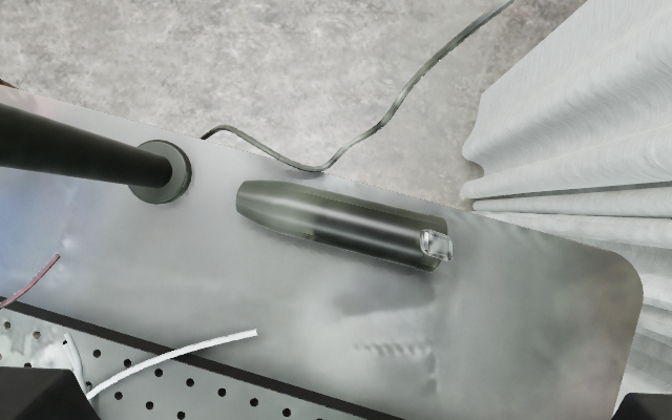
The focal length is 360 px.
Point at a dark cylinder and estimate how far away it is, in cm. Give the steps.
Position in the image: (294, 215)
Edge pixels: (236, 198), (452, 248)
Apparent size = √((452 - 236)² + (248 - 198)²) = 222 px
Actual size ≈ 14.9 cm
Distance from the camera = focal length × actual size / apparent size = 360 × 14.9 / 222 = 24.2 cm
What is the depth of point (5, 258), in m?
0.30
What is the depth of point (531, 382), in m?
0.27
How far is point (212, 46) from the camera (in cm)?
129.7
